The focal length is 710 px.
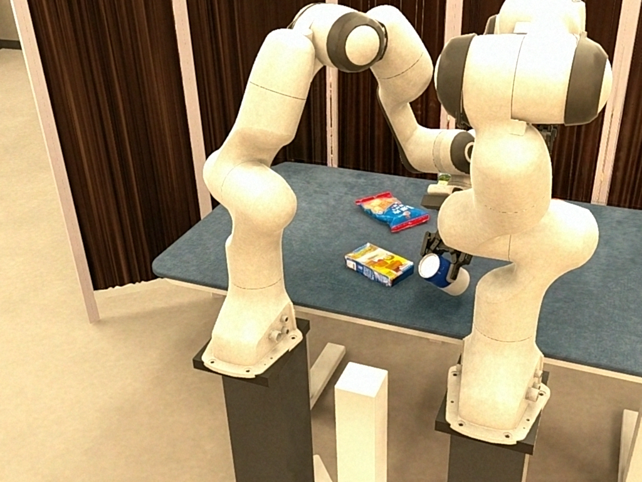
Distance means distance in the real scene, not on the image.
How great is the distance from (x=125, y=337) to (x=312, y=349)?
73.3 cm

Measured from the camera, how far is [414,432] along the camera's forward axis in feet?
7.39

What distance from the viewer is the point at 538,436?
7.268ft

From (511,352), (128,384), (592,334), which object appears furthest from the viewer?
(128,384)

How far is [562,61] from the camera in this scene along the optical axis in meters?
0.85

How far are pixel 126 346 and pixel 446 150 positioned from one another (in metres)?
1.67

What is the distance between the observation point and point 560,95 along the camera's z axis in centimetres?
85.9

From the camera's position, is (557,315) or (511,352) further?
(557,315)

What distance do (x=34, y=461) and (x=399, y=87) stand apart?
5.419 feet

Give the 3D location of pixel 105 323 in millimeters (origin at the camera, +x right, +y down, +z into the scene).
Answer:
(-863, 330, 2836)

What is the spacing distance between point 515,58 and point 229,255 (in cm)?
71.4

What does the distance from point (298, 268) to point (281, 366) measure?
1.263 ft

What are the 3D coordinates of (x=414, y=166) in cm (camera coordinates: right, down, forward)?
(20.9, -16.7, 158.1)

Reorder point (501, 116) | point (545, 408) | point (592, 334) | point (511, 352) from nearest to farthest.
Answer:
point (501, 116) → point (511, 352) → point (592, 334) → point (545, 408)

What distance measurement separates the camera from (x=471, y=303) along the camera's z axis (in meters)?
1.60

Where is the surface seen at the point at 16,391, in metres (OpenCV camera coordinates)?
(-1.071, 0.528, 2.495)

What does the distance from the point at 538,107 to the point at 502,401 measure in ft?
1.80

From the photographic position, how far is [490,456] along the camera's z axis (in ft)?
4.39

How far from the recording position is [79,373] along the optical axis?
257.0cm

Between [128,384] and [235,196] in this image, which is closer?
[235,196]

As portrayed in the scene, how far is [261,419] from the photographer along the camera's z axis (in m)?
1.55

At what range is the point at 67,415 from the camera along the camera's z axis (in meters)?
2.38

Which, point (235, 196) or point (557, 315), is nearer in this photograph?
point (235, 196)
